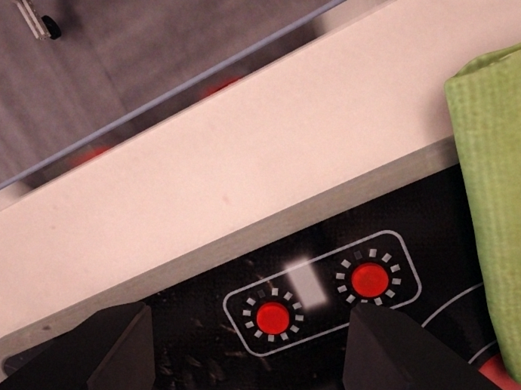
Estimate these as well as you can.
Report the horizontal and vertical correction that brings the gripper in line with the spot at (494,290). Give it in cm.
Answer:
right 7.8 cm / up 0.2 cm
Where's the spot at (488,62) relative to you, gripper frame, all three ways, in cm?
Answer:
right 6.5 cm / up 6.9 cm / forward 2.7 cm
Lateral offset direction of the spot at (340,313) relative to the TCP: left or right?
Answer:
right
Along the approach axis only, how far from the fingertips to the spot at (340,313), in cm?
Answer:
approx. 3.7 cm
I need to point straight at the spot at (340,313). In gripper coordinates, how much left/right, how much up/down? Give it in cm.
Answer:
right 3.3 cm / down 1.3 cm
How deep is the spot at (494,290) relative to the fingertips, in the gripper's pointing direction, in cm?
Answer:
approx. 2.4 cm
